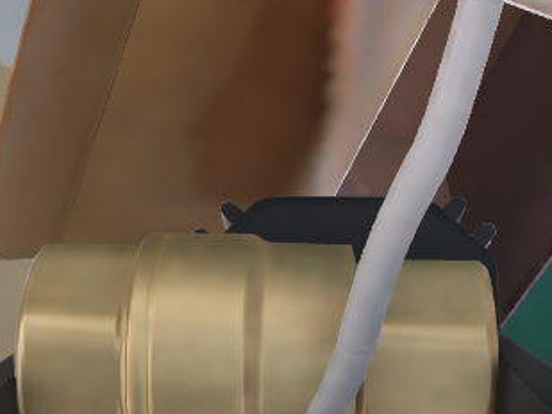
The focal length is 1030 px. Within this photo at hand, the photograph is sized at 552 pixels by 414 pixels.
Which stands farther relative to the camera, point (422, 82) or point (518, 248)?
point (422, 82)

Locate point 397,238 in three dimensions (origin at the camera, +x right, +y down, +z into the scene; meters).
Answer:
(0.012, 0.003, 0.101)

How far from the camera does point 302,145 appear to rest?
267 millimetres

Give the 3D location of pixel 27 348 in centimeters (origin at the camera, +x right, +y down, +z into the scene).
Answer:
(-3.5, 2.0, 14.5)

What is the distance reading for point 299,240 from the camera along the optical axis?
19.3 cm

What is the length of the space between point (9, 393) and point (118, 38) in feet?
0.370

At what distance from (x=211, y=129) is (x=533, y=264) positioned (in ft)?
0.361

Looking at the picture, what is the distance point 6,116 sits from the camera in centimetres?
23.8

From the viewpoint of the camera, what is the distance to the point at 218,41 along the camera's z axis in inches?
9.49

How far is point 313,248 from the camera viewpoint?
154 mm

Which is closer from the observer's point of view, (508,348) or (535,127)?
(508,348)

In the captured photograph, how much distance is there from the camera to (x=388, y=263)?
0.103 metres

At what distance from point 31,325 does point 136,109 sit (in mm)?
114

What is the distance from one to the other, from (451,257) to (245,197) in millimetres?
95

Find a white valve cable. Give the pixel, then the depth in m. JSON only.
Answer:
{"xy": [465, 77], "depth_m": 0.094}

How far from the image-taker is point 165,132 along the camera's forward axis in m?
0.257

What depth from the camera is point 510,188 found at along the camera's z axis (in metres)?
0.333

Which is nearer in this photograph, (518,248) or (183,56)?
(183,56)
